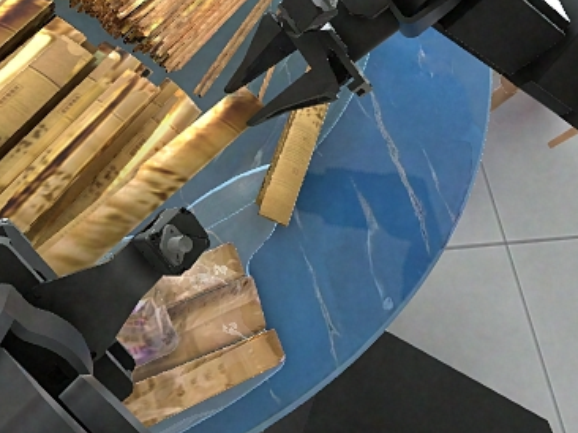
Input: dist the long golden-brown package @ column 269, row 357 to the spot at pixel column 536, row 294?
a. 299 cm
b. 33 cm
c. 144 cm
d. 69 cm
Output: c
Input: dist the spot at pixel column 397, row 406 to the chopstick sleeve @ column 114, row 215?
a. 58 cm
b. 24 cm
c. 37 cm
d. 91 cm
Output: d
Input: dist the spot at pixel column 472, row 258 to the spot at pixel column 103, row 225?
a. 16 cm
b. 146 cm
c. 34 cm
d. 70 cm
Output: b
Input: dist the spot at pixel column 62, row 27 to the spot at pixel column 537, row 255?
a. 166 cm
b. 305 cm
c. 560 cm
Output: a
